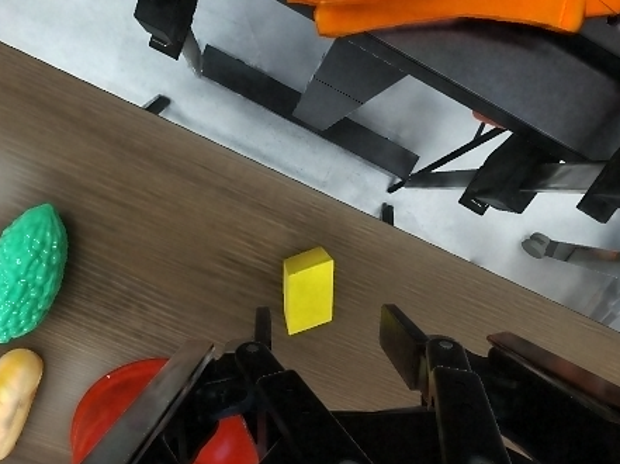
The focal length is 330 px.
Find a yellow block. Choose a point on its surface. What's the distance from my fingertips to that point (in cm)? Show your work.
Where the fingertips would meet: pixel (324, 322), depth ≈ 16.5 cm
Yellow block: pixel (318, 277), depth ≈ 19.7 cm
Forward = object depth − fingertip depth = 19.7 − 16.5 = 3.2 cm
Right of the fingertips ≈ 0.3 cm
Down from the fingertips ≈ -1.9 cm
Straight-line distance = √(forward² + right² + down²) = √(3.2² + 0.3² + (-1.9)²) = 3.7 cm
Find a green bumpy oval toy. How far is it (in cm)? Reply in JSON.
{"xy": [6, 312], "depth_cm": 19.6}
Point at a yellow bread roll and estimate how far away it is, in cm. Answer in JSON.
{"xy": [0, 426], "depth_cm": 24.0}
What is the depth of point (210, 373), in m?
0.105
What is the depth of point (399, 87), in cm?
82.1
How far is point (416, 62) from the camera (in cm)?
16.9
